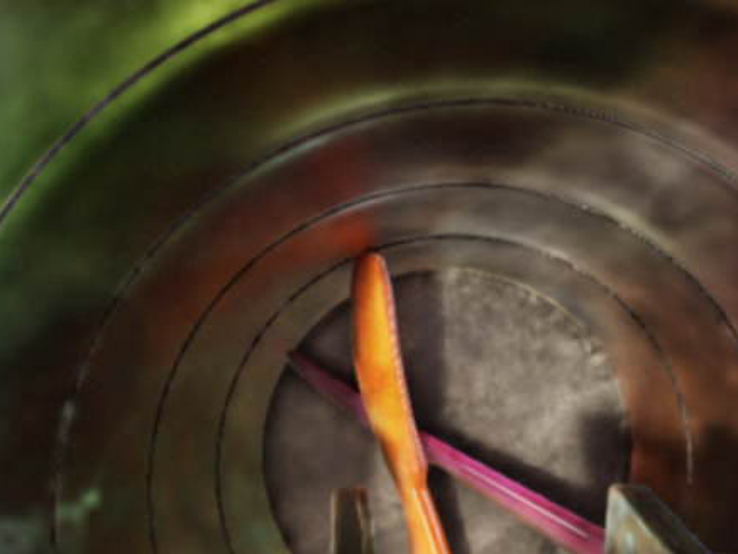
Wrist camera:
1. How far does the hand need to go straight ahead to be even with the orange plastic knife seen at (374, 305)? In centimeters, please. Leave out the unit.
16.0
2. How far does the hand need to go straight ahead to be even with point (552, 83)? In centimeters, please. Leave out the unit.
5.3
3. How far does the hand need to go straight ahead to be even with the purple plastic knife seen at (523, 507)? In centimeters, please. Leave out the unit.
13.9
